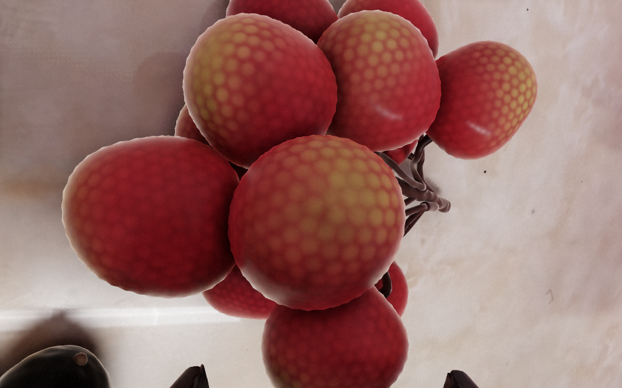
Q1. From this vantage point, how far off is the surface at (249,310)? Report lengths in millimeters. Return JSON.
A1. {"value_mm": 136}

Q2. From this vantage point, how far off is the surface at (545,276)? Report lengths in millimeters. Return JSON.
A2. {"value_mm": 299}

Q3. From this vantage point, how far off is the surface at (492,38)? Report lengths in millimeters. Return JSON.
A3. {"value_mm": 214}

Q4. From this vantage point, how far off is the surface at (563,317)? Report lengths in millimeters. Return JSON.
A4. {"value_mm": 330}

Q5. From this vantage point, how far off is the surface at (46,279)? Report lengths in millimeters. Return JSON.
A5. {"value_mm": 131}

